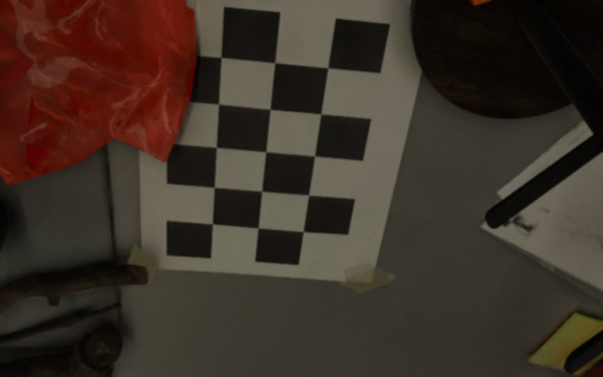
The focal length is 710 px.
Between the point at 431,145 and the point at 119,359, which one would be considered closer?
the point at 431,145

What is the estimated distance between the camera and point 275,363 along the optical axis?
2.425 ft

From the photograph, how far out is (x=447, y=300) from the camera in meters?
0.689

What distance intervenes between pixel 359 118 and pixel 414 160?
0.064 meters

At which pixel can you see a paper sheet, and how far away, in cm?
(578,134), 57.6 cm

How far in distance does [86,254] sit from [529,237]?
40.0 centimetres

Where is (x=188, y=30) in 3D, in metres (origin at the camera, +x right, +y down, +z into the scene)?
(-0.082, -0.115, 0.514)

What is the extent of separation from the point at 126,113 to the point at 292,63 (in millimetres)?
133

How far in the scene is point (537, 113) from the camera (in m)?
0.548

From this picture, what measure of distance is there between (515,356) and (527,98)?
0.320 m

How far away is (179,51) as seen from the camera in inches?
20.40

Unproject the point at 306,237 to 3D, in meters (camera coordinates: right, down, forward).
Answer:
(0.005, 0.044, 0.636)

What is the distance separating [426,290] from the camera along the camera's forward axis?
68.1cm

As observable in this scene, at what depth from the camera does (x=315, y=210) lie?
2.027 feet

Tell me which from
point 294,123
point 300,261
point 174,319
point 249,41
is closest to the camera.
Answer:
point 249,41

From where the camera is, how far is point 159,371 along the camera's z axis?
74.3 cm

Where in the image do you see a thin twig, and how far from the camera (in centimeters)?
[31, 331], 68.5 centimeters

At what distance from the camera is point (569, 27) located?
507 mm

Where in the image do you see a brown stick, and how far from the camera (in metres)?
[57,287], 0.634 metres

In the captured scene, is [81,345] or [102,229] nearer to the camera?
[102,229]
